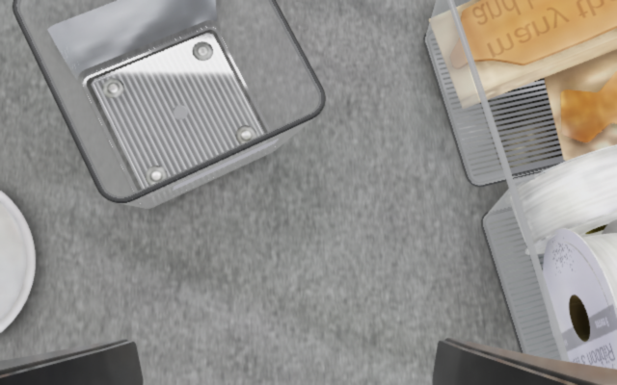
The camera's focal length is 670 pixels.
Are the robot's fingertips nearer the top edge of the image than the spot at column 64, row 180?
no
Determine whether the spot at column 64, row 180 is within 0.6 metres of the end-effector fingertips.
yes
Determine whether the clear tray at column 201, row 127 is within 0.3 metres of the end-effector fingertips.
yes
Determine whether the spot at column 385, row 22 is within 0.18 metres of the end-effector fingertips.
no
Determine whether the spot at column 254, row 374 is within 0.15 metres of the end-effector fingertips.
no
